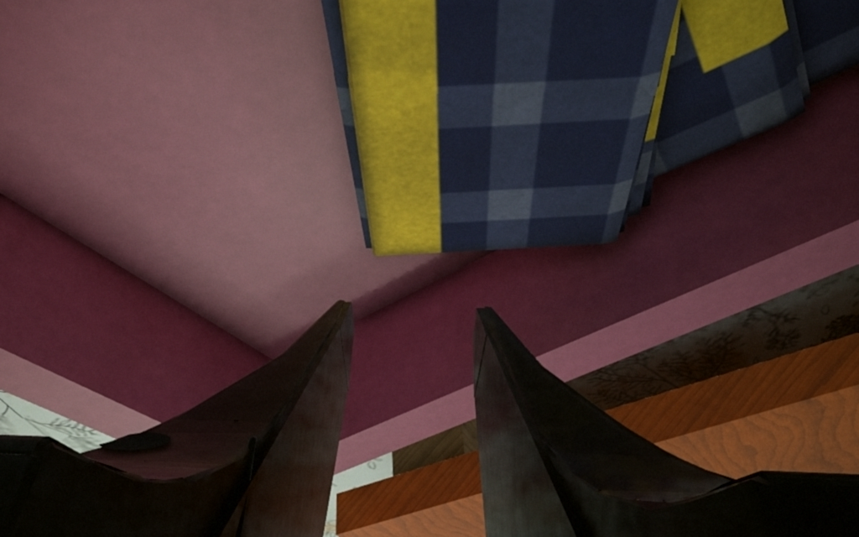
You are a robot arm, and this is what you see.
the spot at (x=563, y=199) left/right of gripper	Right
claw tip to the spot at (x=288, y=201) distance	5.2 in
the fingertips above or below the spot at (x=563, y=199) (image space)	Below
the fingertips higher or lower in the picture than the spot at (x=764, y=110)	Lower
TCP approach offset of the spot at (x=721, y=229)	2.8 in
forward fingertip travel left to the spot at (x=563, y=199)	3.0 in
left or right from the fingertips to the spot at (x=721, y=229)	Right
